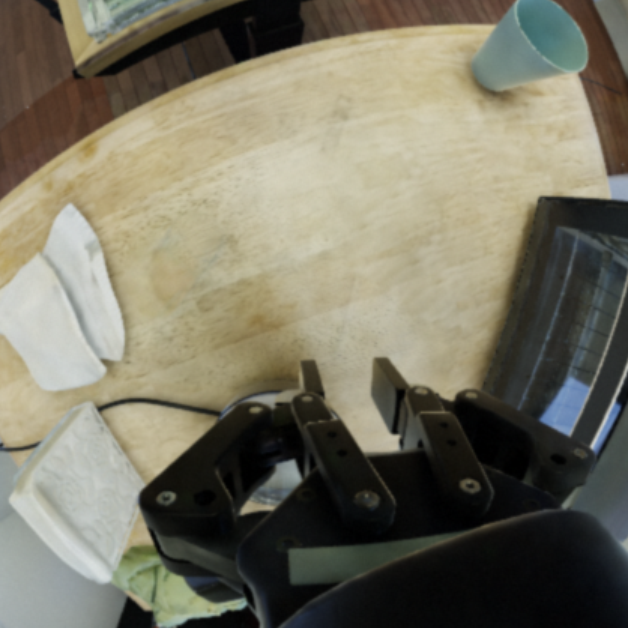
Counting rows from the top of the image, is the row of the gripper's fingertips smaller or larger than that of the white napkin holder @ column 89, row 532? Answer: smaller
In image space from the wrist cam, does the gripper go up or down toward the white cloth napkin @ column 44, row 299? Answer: up
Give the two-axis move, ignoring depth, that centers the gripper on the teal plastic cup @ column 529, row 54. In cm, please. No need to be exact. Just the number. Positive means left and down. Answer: (-19, -25)
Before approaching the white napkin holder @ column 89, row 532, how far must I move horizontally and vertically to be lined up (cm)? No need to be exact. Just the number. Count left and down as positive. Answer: (25, 22)
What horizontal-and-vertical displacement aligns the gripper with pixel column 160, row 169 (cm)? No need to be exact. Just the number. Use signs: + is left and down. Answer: (16, -14)
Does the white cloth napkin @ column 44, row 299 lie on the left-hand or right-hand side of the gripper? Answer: left
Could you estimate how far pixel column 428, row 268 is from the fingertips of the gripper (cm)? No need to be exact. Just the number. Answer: 26
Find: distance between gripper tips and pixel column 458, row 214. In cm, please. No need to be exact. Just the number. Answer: 29
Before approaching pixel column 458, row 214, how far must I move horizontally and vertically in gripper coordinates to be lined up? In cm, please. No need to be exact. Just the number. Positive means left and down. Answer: (-17, -10)
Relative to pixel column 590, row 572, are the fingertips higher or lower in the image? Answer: higher
